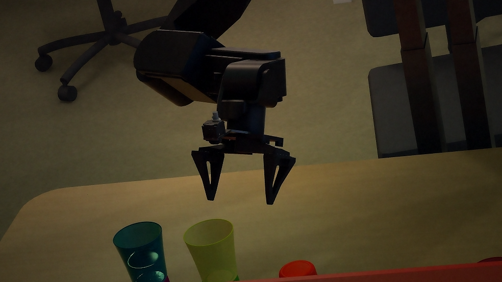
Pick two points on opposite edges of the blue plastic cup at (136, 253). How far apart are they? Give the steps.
Real size ≈ 6.7 cm
Edge pixels: (120, 255), (163, 250)
Apparent size = √((163 - 120)² + (255 - 250)²) = 43 px
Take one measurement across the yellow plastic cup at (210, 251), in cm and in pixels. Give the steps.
Real size ≈ 6.7 cm
Edge pixels: (190, 253), (234, 249)
Apparent size = √((234 - 190)² + (253 - 249)²) = 44 px
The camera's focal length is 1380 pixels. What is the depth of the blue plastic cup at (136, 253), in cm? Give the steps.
Distance from the camera = focal length · real size / apparent size = 1380 · 6.7 / 43 = 215.0 cm
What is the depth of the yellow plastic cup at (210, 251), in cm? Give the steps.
Distance from the camera = focal length · real size / apparent size = 1380 · 6.7 / 44 = 210.1 cm
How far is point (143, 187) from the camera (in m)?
2.619
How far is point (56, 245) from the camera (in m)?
2.489
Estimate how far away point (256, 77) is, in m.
2.045
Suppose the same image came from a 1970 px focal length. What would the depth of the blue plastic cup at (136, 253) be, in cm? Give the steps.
Distance from the camera = focal length · real size / apparent size = 1970 · 6.7 / 43 = 307.0 cm
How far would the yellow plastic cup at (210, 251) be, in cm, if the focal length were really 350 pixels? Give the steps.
Distance from the camera = focal length · real size / apparent size = 350 · 6.7 / 44 = 53.3 cm
